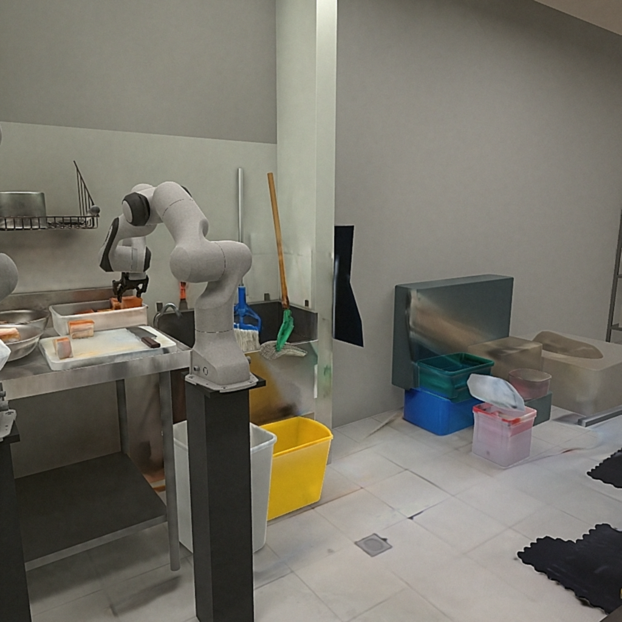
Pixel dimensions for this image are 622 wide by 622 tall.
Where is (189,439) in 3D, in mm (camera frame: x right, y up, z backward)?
(-370, -390, -1565)

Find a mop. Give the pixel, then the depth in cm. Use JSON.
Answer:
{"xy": [284, 348], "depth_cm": 233.6}

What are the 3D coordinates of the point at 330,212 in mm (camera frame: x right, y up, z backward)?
(91, 468, -2463)

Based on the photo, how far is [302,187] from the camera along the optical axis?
8.118 ft

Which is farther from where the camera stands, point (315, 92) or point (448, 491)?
point (448, 491)

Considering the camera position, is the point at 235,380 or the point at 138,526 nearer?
the point at 235,380

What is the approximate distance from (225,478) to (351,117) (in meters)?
2.113

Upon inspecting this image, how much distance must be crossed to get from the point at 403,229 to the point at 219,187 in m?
1.270

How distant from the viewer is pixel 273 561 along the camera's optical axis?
1.975m

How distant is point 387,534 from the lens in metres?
2.148

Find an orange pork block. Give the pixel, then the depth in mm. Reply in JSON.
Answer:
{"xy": [78, 327], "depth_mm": 1827}

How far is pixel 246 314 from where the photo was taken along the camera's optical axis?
2.553 metres

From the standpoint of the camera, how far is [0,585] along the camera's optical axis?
47.32 inches

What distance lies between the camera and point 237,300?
8.631ft

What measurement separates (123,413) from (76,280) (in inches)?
24.27

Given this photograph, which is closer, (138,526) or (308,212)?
(138,526)

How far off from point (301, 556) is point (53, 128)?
1938mm

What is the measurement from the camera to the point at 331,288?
2.544 metres

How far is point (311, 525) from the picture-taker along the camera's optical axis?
2204mm
